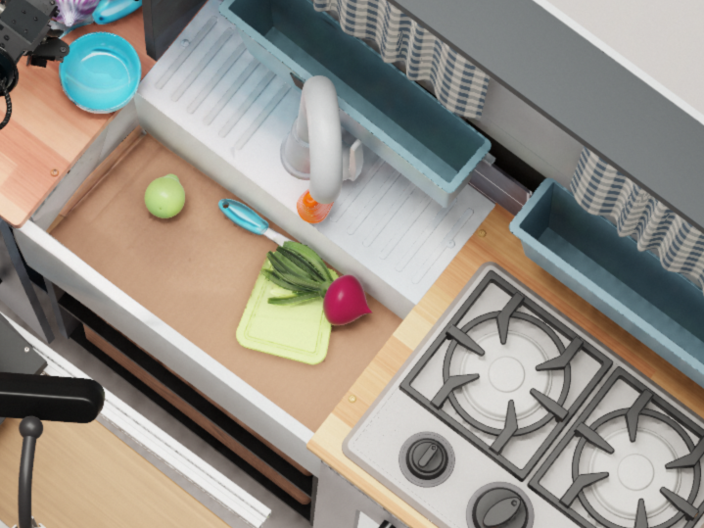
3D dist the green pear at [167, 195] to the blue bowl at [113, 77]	0.12m
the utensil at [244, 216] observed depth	2.61m
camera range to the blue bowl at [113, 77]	2.54m
